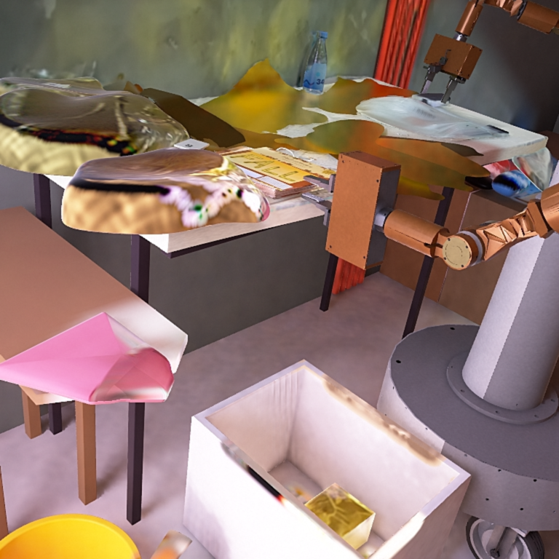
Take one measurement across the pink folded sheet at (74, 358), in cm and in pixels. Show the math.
Real span ≈ 21.0 cm
Opposite edges: (3, 361), (164, 356)
Span in the image = √((164 − 3)² + (361 − 356)²) = 161 px
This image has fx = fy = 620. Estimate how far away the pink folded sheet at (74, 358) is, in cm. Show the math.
Depth = focal length × real span / span in the image = 620 × 21.0 / 161 = 80.9 cm
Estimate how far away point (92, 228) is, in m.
0.794
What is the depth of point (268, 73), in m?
1.657
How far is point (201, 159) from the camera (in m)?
0.923
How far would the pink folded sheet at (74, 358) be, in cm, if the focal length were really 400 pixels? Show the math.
Depth = focal length × real span / span in the image = 400 × 21.0 / 161 = 52.2 cm
